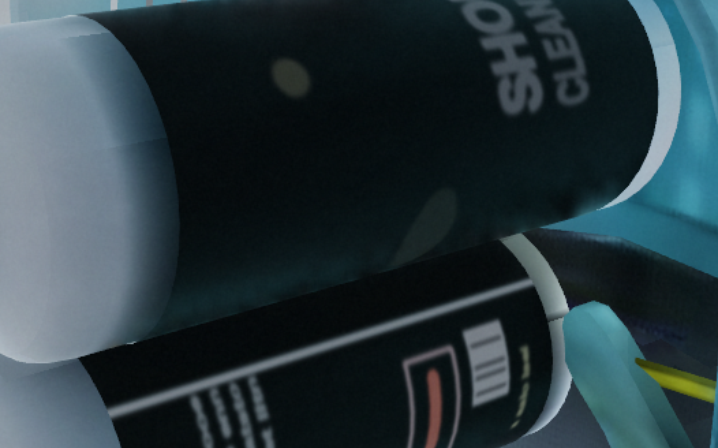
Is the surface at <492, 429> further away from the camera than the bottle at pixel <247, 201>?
yes
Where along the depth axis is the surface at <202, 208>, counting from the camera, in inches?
7.2 inches
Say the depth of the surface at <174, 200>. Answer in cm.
17.9 centimeters
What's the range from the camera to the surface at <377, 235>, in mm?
210 millimeters
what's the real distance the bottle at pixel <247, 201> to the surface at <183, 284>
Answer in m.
0.015 meters
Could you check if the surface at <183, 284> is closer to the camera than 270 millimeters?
yes
